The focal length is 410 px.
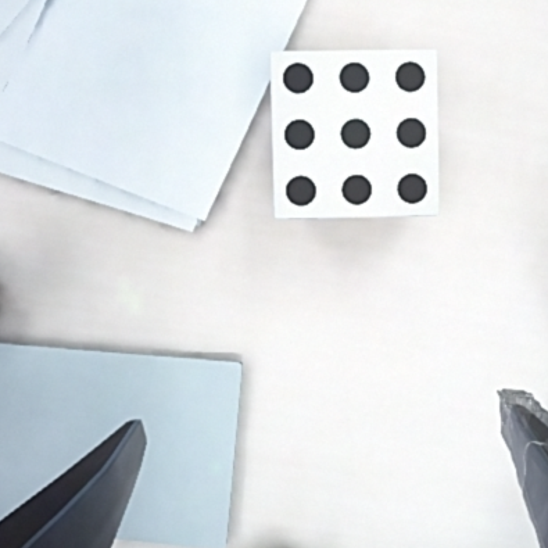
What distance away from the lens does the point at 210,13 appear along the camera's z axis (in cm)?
18.2

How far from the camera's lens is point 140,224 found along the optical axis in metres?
0.210

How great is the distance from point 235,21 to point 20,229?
5.46 inches

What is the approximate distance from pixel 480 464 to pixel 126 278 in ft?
0.632

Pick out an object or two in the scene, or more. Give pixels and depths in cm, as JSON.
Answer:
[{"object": "white dotted cube", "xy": [383, 131], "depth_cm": 12.8}]

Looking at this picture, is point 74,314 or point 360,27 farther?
point 74,314

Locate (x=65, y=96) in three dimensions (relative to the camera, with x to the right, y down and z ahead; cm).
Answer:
(-9.0, -8.4, 20.1)

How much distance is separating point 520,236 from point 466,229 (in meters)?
0.027

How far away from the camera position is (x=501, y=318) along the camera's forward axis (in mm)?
184

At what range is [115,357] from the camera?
217mm

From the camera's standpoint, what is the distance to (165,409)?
21.7 centimetres

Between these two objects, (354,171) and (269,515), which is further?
(269,515)

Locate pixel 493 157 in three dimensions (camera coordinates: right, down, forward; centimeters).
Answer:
(10.5, -5.7, 17.2)

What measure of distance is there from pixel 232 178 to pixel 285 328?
0.076 m

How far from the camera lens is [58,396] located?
0.225 m

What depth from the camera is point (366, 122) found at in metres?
0.128

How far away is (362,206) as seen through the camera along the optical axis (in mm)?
133
